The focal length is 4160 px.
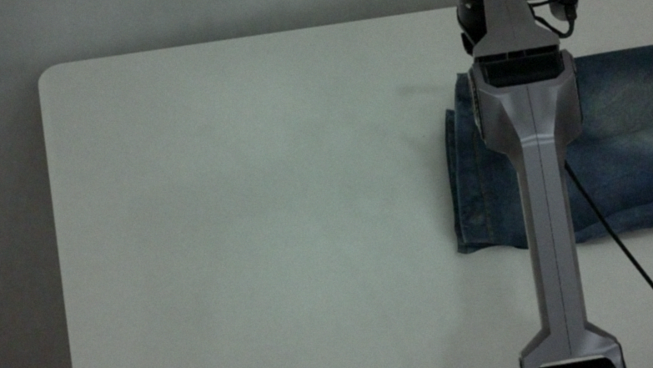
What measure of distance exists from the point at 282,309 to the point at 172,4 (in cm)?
41.3

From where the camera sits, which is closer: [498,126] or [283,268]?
[498,126]

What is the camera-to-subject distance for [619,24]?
4431mm

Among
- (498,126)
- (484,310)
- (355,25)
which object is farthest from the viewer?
(355,25)

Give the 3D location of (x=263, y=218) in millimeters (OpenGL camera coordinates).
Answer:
(-65, -35, -4290)

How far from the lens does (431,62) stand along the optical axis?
4.416 m

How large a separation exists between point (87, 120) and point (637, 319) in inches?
25.36

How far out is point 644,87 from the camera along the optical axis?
166.59 inches

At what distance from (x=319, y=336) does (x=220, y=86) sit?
365mm

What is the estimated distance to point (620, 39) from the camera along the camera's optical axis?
4.417 metres

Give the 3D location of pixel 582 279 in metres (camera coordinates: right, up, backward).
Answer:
(0.259, -0.097, -4.203)

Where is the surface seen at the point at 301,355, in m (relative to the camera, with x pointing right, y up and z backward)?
(-0.025, -0.171, -4.167)

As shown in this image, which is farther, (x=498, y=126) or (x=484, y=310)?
(x=484, y=310)

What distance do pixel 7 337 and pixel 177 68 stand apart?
1.678 feet

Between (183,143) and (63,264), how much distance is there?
0.198 metres

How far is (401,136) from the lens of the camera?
4350 millimetres

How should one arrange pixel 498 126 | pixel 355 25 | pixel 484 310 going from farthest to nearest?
1. pixel 355 25
2. pixel 484 310
3. pixel 498 126

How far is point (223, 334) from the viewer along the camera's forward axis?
4.193 metres

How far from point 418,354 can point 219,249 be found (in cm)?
25.1

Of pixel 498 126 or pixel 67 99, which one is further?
pixel 67 99

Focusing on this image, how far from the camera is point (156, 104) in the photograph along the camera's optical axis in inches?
173.49

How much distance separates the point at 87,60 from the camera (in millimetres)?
4457

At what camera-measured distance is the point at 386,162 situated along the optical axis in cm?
432.8
